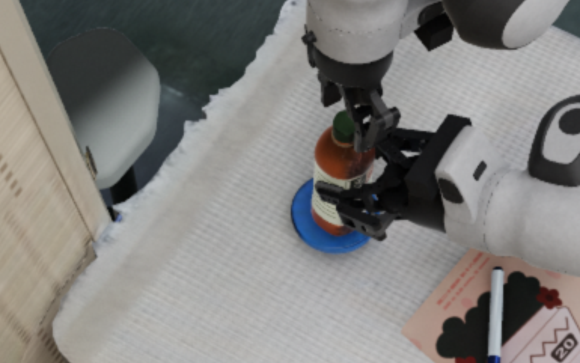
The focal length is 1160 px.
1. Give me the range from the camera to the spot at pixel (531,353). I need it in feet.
Approximately 4.2 ft.
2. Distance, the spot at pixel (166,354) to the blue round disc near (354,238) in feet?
Approximately 0.8 ft.
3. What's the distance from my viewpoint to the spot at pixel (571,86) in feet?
Approximately 4.8 ft.
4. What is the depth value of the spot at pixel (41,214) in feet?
Approximately 4.0 ft.
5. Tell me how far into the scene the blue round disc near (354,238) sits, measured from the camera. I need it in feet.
Approximately 4.4 ft.
